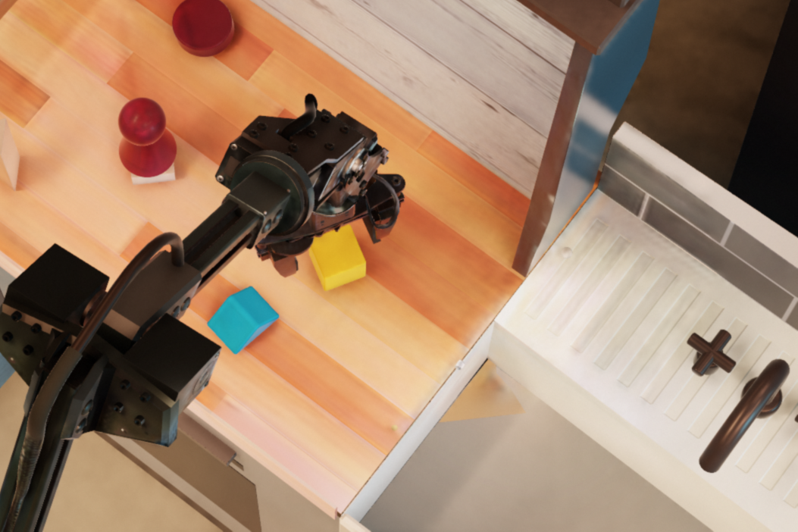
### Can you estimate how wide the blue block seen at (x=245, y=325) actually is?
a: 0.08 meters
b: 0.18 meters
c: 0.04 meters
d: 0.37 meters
c

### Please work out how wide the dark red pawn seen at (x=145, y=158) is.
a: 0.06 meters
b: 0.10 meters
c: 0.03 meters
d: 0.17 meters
c

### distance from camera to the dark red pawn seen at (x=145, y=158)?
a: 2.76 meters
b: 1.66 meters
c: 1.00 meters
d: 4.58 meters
b

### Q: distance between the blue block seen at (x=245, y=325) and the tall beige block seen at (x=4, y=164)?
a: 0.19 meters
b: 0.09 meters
a

